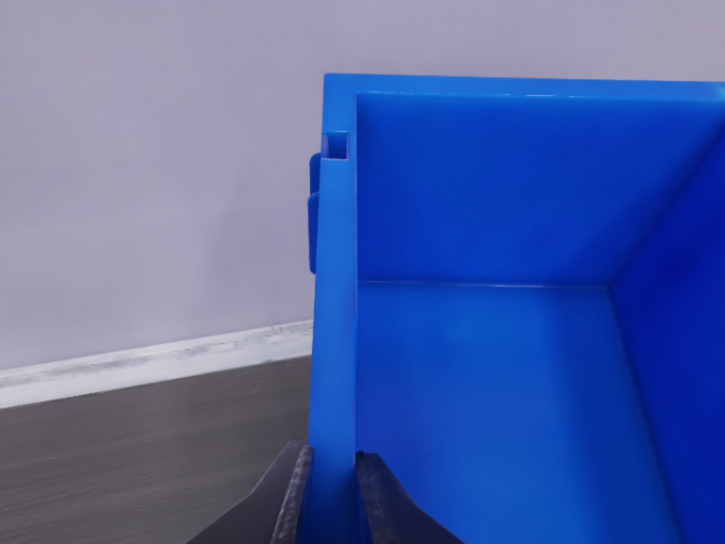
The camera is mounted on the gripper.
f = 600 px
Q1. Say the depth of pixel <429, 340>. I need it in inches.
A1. 10.9

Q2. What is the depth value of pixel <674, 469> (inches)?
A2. 9.4

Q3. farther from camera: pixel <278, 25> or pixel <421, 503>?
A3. pixel <278, 25>

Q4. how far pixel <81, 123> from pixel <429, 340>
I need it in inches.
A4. 7.8

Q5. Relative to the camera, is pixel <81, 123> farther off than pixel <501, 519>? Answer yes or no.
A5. yes

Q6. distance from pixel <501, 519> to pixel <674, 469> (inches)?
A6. 2.7

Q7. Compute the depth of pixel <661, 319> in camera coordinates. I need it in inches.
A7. 9.9

